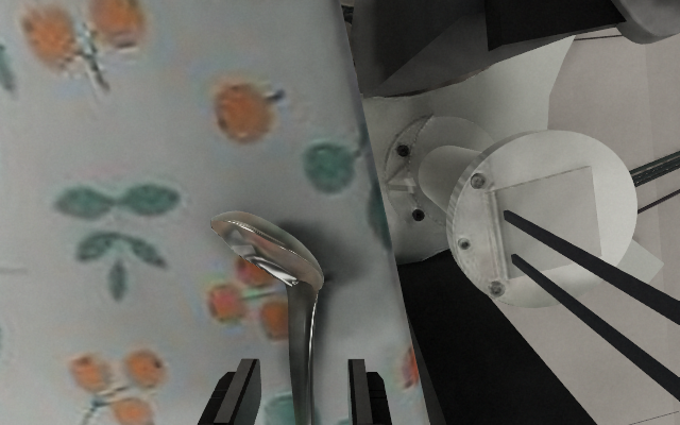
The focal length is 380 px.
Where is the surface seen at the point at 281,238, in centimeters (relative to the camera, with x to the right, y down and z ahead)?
(-2.1, 0.9, 13.3)

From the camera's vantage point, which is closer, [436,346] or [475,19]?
[475,19]

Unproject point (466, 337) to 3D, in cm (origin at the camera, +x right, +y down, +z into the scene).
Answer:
(18.1, 17.8, 54.2)

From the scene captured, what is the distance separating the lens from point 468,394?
438 mm

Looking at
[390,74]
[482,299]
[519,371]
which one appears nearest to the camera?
[390,74]

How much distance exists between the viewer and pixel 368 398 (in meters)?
0.134

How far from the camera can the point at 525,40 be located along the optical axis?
144 mm

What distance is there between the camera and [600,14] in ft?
0.464

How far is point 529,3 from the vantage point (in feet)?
0.461

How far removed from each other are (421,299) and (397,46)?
47.9cm

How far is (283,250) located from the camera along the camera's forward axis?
0.524ft

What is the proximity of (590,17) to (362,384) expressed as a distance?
0.160m

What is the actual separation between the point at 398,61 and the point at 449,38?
10.7 cm

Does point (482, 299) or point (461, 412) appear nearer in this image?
point (461, 412)

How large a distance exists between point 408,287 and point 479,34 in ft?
1.875

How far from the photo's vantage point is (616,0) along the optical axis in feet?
0.455

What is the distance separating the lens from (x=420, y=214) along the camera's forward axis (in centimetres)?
80.3
